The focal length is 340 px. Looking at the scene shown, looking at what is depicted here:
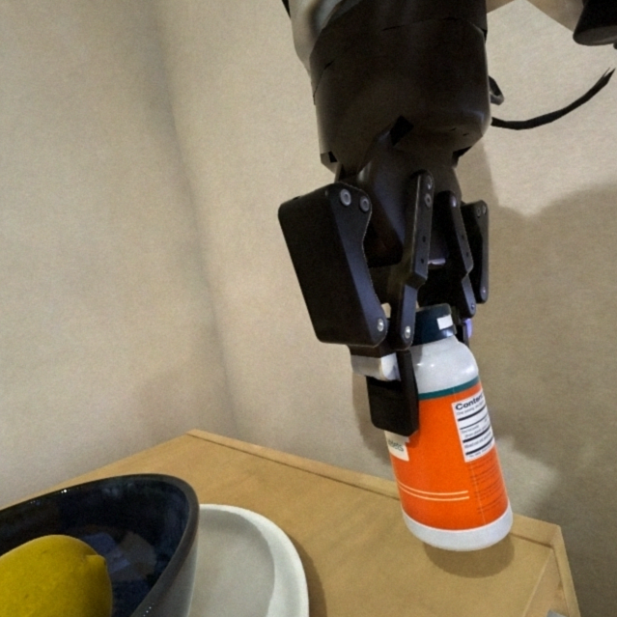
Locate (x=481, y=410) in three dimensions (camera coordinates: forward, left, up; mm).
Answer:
(155, -77, -46)

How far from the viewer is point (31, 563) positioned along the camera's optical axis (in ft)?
0.463

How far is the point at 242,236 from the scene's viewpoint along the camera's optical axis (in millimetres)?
590

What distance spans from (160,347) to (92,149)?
14.69 inches

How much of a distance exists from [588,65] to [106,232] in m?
0.656

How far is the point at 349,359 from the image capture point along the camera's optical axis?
0.448 metres

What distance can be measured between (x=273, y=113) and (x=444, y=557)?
1.740 feet

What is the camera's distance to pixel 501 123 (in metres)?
0.216

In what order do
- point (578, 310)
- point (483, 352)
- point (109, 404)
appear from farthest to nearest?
point (109, 404)
point (483, 352)
point (578, 310)

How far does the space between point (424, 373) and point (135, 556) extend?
0.694 ft

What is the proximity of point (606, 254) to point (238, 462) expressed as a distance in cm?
41.4

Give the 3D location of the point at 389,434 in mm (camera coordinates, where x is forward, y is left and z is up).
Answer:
(167, -39, -61)

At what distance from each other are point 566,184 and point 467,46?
0.193m

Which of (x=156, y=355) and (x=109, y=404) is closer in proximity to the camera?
(x=109, y=404)

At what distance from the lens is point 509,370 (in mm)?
310

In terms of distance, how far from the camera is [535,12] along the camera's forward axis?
26.5cm

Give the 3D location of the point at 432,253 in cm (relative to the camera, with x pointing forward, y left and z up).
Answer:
(16.0, -5.7, 2.5)

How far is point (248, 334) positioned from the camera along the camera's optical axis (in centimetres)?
61.6

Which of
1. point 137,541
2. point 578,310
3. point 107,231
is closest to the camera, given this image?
point 137,541

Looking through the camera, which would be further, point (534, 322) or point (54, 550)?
point (534, 322)

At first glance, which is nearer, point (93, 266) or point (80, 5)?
point (93, 266)

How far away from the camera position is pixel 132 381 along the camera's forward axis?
1.926 feet

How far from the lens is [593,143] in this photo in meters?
0.250
